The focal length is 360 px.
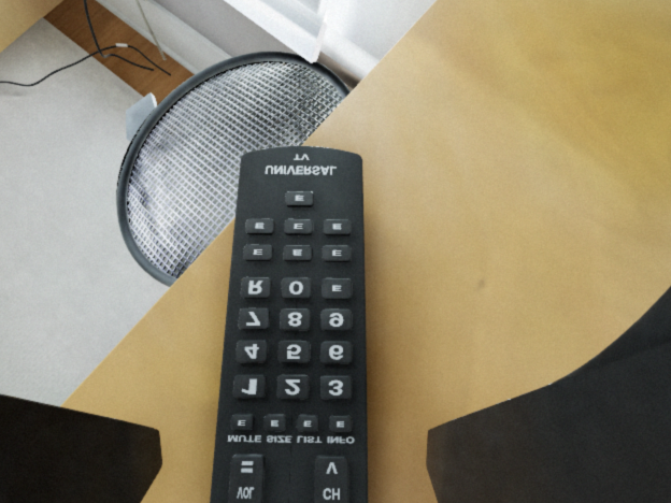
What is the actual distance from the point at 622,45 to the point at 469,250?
139 mm

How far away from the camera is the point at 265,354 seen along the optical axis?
0.119m

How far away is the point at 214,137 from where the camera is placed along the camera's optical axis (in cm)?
51.8

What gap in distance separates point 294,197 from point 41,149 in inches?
48.76

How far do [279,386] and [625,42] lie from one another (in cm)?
23.4

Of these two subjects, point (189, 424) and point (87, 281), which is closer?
point (189, 424)

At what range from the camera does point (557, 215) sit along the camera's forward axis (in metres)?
0.161

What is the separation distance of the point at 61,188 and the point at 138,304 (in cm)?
40.8

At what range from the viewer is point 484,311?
0.493ft

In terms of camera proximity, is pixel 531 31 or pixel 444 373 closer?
pixel 444 373

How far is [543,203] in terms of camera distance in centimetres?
16.2

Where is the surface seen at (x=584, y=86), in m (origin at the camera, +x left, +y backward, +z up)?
(-0.122, -0.177, 0.081)

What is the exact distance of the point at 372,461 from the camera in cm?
13.6

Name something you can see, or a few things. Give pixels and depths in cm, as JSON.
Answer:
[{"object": "black remote control", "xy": [315, 296], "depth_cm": 12.6}]

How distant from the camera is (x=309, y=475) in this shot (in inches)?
4.41

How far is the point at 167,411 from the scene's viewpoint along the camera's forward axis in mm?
140

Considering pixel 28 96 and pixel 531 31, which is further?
pixel 28 96

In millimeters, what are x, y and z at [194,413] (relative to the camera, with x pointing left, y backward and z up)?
(55, -140, -63)
